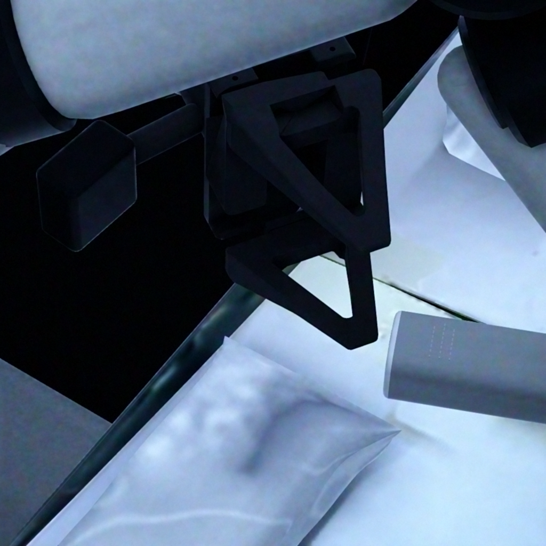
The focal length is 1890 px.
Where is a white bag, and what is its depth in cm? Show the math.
Pixel: (267, 474)
Endpoints: (155, 428), (299, 543)
Apparent span = √((299 - 155)² + (543 - 428)²) = 184 px
Physical span ≈ 9.3 cm
Distance from the camera = focal length × physical span / apparent span = 1890 × 9.3 / 184 = 95.5 cm
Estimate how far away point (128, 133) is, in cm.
218.0
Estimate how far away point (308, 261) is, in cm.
108.7
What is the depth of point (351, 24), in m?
0.578
